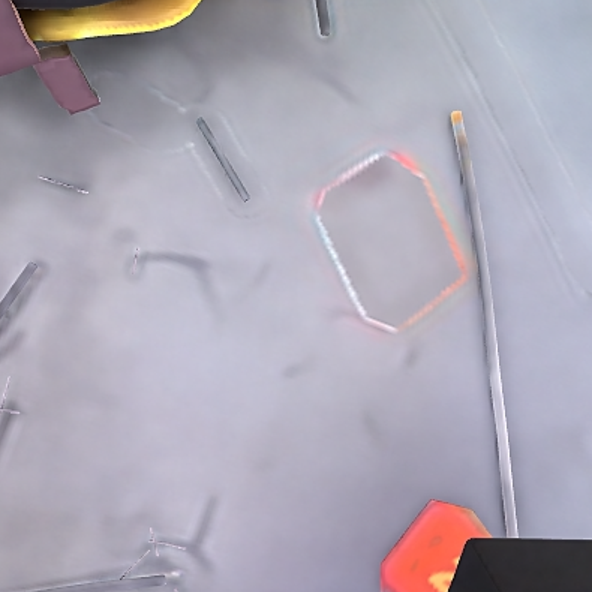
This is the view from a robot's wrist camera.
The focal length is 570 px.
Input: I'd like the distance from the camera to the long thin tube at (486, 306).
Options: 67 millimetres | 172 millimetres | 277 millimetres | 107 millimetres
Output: 277 millimetres
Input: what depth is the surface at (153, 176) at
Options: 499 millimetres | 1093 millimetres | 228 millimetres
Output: 228 millimetres
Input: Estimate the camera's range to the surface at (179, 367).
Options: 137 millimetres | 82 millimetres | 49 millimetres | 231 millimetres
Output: 231 millimetres
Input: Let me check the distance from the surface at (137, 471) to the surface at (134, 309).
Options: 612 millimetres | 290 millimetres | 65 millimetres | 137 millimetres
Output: 65 millimetres
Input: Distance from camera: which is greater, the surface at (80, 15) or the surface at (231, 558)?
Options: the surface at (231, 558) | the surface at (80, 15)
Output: the surface at (231, 558)
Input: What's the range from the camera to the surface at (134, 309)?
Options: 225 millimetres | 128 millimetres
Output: 225 millimetres
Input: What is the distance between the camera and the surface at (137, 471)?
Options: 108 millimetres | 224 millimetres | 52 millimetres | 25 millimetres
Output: 224 millimetres
